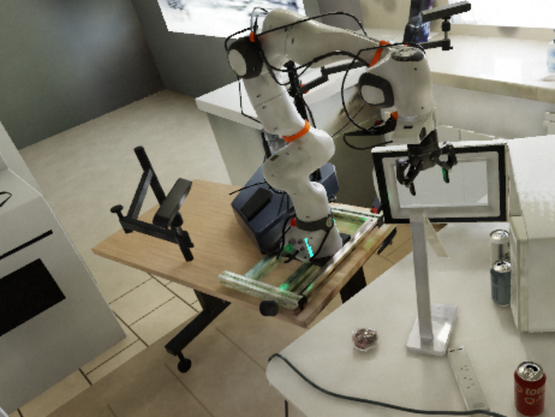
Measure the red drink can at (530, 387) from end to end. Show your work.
Actual span ≈ 12.6 cm
Endpoints: (530, 360), (530, 416)
Apparent span = 416 − 360 = 56 px
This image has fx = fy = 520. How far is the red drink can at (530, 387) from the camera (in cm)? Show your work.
Depth = focal length × actual span ÷ apparent span = 520 × 12.6 ÷ 56 = 117.0 cm
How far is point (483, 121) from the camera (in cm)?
246.3
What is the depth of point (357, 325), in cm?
150.3
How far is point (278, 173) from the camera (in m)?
1.49
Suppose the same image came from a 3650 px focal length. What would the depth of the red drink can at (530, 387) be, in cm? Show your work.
Depth = focal length × actual span ÷ apparent span = 3650 × 12.6 ÷ 56 = 821.2 cm
